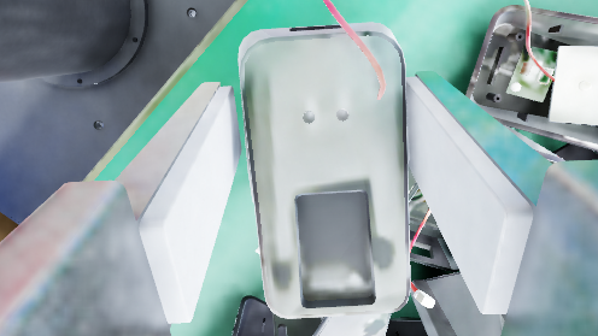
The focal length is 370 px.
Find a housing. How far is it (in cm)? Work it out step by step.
Position in the image: (298, 139)
Edges: (244, 131), (407, 122)
Size in pixels = √((407 − 244)² + (131 − 122)²) = 163 px
True size ≈ 3.4 cm
Distance from the camera = focal length × true size / size in pixels = 370 × 3.4 / 163 = 7.7 cm
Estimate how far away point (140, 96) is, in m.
0.488
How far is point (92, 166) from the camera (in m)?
0.507
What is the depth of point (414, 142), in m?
0.077
